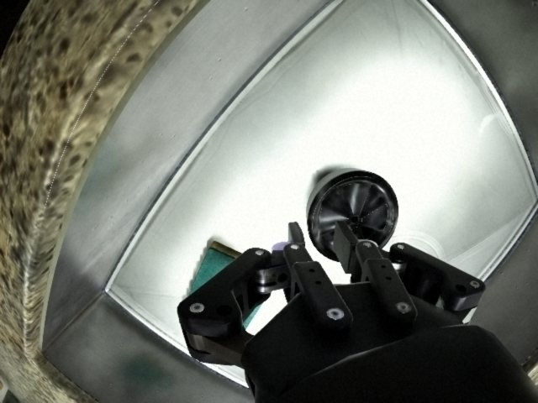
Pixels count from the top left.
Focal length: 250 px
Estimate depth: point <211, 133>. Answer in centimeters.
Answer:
21.2
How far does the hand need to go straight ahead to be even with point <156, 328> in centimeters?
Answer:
6.2
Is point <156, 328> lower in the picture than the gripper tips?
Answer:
yes
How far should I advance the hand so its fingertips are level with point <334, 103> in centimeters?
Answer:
6.3
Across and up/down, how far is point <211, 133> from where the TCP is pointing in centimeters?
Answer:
8.5 left; 6.8 up
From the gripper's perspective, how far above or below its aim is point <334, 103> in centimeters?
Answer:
9.6 up
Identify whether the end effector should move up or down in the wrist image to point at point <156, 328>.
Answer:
down
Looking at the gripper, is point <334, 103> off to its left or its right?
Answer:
right
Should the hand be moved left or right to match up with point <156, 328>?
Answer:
left
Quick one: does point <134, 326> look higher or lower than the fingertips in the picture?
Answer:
lower
